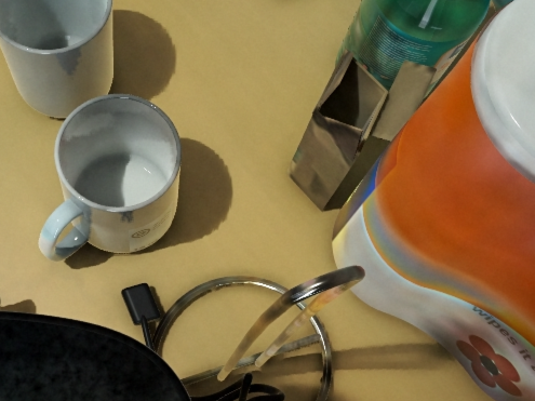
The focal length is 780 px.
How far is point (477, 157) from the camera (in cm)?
36.8
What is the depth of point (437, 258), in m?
0.469
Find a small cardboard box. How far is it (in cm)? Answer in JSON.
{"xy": [319, 150], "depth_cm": 56.5}
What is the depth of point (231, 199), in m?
0.635
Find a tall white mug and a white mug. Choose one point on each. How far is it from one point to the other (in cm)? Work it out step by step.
Tall white mug: at (44, 25), depth ≈ 64.8 cm
White mug: at (109, 162), depth ≈ 63.3 cm
Difference across the image ≈ 12.6 cm
Depth difference = 64.8 − 63.3 = 1.5 cm
Straight-line distance = √(difference across the image² + depth difference²) = √(12.6² + 1.5²) = 12.7 cm
